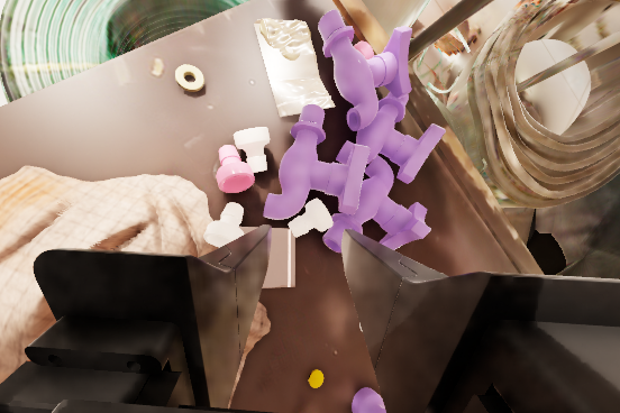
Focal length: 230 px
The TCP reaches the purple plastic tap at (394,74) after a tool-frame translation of 7.3 cm to the right, 8.6 cm up and 12.8 cm forward.
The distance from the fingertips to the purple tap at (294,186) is 5.7 cm.
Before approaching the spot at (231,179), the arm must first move 5.1 cm to the left and 1.5 cm up.
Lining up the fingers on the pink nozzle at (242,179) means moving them 4.5 cm to the left and 1.4 cm up.
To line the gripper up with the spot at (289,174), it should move 1.1 cm to the left and 1.8 cm up.
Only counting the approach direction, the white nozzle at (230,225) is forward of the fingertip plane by 2.7 cm.
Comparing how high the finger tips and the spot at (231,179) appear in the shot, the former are lower.
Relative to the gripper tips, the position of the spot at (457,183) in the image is higher.
